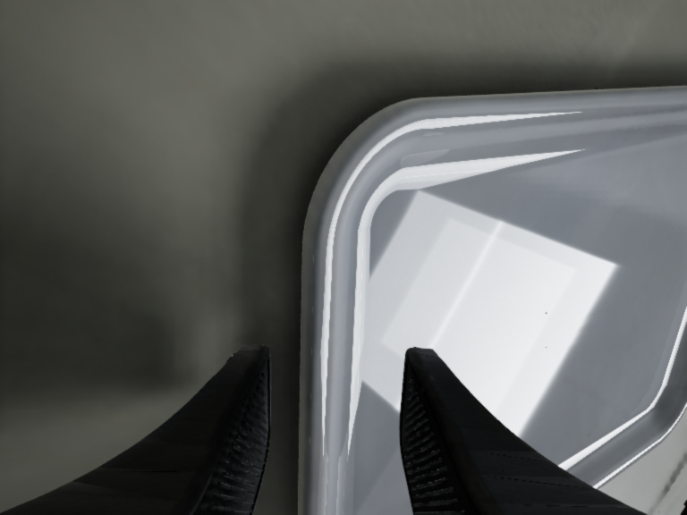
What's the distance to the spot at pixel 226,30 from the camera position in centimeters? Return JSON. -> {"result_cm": 10.6}
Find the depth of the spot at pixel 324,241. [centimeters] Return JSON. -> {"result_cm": 12.1}
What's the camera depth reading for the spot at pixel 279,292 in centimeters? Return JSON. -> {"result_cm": 13.5}
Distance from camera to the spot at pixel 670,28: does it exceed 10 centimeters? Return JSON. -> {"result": true}
